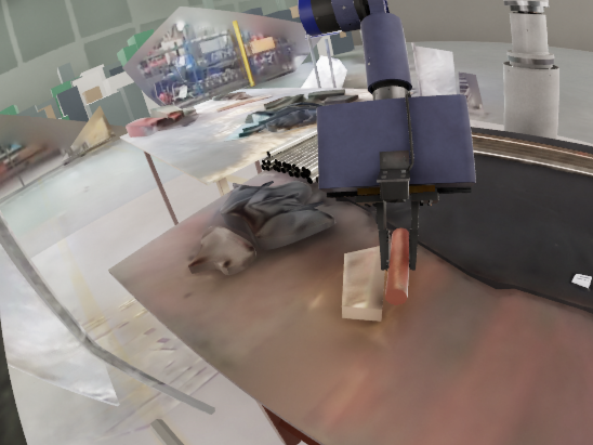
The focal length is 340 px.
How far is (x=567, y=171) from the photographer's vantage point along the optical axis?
44.0 centimetres

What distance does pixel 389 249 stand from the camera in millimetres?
314

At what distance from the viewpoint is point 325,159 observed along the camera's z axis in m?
0.32

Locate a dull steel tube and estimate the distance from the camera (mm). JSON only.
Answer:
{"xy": [477, 151], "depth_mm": 549}

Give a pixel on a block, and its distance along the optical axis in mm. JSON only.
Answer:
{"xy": [371, 275], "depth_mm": 329}

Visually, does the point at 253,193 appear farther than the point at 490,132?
No

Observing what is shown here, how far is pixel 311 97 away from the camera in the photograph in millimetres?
1120

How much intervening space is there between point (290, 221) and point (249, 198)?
0.310 ft

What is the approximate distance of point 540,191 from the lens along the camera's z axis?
0.42 metres

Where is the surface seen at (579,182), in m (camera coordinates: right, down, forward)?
(0.453, -0.063, 0.412)

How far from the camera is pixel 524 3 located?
573 mm

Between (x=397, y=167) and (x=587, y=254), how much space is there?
0.26 metres

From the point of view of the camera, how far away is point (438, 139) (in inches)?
11.13

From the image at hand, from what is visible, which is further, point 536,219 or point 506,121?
point 506,121

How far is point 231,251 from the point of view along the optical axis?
0.44 metres

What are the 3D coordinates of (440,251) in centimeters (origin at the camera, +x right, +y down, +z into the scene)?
(16.5, 3.3, 36.6)

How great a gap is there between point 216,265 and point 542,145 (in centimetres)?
60.7

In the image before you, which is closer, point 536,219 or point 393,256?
point 393,256

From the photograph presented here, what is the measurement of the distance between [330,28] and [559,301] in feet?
1.25

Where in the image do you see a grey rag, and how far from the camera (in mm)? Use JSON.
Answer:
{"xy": [273, 220], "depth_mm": 452}
